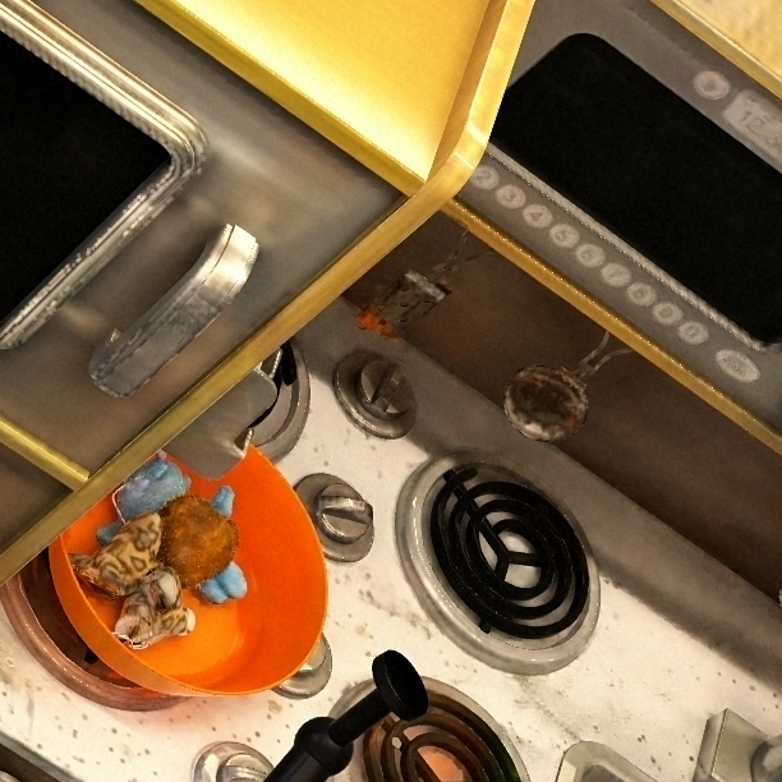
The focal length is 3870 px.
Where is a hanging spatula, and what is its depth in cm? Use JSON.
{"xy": [437, 291], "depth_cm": 204.4}
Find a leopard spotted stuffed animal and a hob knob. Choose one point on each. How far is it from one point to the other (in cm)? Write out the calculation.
Leopard spotted stuffed animal: pixel (142, 605), depth ≈ 189.5 cm
Hob knob: pixel (337, 505), depth ≈ 203.7 cm
Difference in the image plane ≈ 10.6 cm
Depth difference = 203.7 - 189.5 = 14.2 cm
Total distance = √(difference in the image plane² + depth difference²) = √(10.6² + 14.2²) = 17.7 cm
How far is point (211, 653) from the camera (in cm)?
193.3
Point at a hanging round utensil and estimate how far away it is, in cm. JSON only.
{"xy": [550, 392], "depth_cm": 208.1}
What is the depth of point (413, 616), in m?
2.06
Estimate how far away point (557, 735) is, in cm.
208.1
